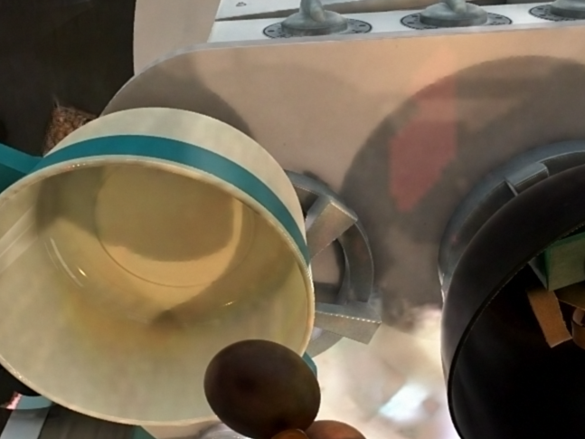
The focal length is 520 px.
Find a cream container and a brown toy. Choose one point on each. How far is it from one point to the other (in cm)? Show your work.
Cream container: pixel (156, 278), depth ≈ 25.4 cm
Brown toy: pixel (265, 405), depth ≈ 14.4 cm
Offset in the image plane ≈ 6.3 cm
Depth offset = 25.4 - 14.4 = 11.0 cm
Total distance = sqrt(offset in the image plane^2 + depth offset^2) = sqrt(6.3^2 + 11.0^2) = 12.7 cm
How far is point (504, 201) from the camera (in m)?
0.27
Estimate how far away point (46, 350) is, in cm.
21.8
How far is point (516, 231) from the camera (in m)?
0.20
